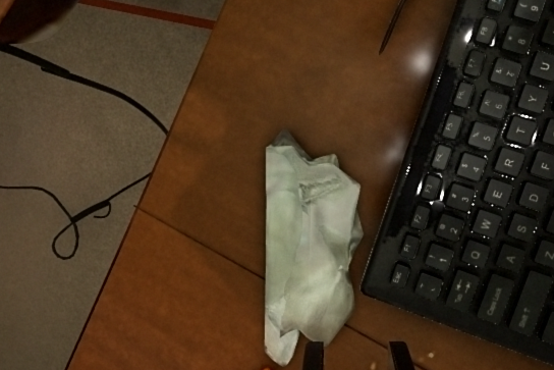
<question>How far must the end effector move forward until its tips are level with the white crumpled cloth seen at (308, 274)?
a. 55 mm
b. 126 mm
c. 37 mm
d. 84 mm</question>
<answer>b.</answer>
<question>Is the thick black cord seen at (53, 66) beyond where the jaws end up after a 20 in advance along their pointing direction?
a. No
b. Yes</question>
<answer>a.</answer>
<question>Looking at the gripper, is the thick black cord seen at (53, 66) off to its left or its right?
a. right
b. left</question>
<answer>b.</answer>
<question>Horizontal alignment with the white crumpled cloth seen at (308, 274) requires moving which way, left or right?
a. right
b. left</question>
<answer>b.</answer>
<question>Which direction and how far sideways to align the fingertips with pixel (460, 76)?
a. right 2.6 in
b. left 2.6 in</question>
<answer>a.</answer>
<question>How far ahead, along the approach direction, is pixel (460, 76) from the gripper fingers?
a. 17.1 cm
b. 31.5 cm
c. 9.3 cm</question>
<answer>c.</answer>
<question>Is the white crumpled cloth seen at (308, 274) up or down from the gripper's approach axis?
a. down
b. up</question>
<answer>a.</answer>
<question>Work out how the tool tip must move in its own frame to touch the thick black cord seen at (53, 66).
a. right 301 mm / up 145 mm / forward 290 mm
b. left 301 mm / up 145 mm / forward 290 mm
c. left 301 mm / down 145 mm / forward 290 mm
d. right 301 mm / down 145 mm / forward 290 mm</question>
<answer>b.</answer>
